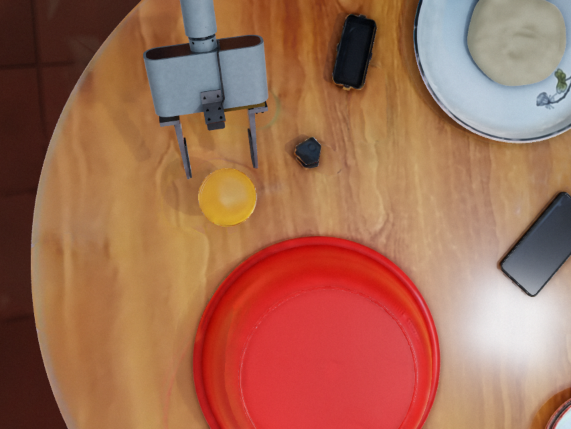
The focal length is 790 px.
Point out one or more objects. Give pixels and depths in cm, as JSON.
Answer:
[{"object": "black phone", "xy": [551, 227], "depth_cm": 127.6}, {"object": "black rectangular case", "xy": [360, 55], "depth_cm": 126.2}]

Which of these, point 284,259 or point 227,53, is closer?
point 227,53

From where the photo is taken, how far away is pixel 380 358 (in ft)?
3.71

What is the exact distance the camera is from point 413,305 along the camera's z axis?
1206 mm

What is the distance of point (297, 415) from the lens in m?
1.12

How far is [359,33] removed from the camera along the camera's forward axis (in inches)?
49.70

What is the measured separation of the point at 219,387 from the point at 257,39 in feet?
1.62

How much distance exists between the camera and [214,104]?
1.06 metres

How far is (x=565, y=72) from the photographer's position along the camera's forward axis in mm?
1281

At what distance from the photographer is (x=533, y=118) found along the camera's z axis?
1275 mm

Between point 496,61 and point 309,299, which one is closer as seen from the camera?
point 309,299

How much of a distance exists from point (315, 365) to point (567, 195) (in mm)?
511

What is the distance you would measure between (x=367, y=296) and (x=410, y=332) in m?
0.08

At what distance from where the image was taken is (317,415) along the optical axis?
1.12m

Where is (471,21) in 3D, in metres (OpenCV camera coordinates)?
(0.298, -0.309, 1.256)

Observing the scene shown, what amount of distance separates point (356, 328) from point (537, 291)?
1.124 ft

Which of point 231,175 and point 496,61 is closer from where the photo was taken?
point 231,175

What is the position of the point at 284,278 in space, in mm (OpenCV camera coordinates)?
(-1, 93, 1139)
